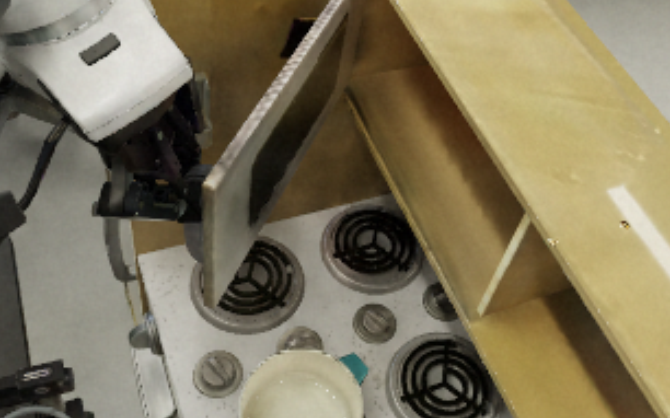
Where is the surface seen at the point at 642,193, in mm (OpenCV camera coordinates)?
(225, -11, 546)

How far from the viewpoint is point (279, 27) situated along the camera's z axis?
748 millimetres

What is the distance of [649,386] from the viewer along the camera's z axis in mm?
451

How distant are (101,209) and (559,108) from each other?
0.343 meters

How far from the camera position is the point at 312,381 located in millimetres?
863

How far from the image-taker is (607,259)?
505 millimetres

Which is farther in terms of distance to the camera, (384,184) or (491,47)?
(384,184)

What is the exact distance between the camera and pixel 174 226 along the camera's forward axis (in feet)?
3.091

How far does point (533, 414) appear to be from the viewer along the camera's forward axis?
62.4cm

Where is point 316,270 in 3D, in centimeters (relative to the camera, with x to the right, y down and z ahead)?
(-2.2, 7.6, 97.6)

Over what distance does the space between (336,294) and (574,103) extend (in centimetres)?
45.0

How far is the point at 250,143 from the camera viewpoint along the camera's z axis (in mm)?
561

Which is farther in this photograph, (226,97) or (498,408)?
(498,408)

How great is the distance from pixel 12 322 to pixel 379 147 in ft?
1.196

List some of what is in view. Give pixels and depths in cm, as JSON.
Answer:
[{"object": "microwave door", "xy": [244, 180], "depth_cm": 58.2}]

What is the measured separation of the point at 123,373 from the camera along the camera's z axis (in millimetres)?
1472

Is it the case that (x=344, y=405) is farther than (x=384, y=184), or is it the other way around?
(x=384, y=184)

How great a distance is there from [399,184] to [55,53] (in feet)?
1.356
